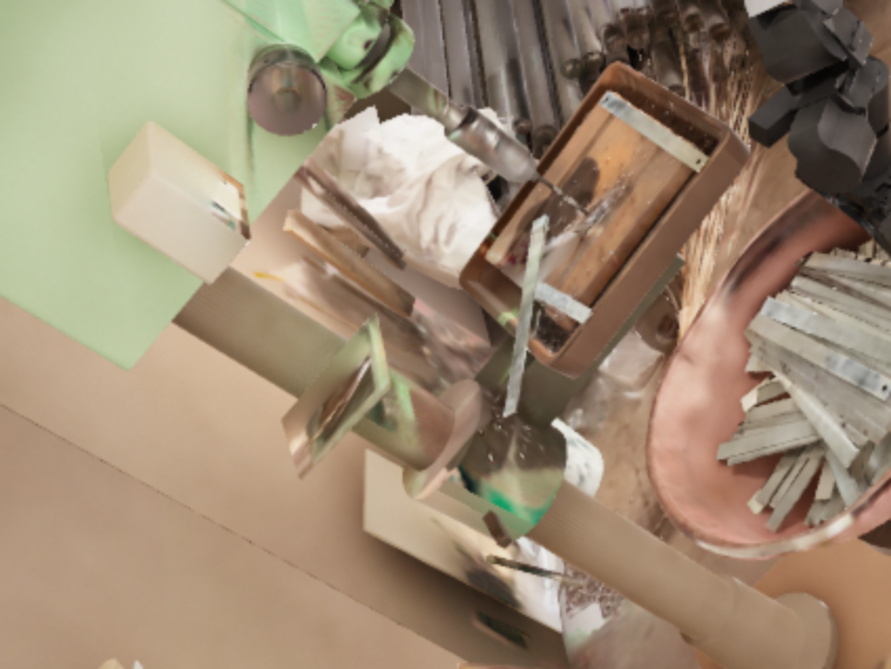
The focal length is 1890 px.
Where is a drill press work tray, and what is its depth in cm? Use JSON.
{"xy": [613, 244], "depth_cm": 216.0}
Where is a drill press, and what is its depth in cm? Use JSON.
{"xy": [388, 57], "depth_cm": 198.7}
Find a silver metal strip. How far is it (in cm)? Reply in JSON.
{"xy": [831, 361], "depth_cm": 183.9}
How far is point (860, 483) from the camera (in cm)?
180.2
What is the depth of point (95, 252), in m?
2.054
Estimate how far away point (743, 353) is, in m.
2.023
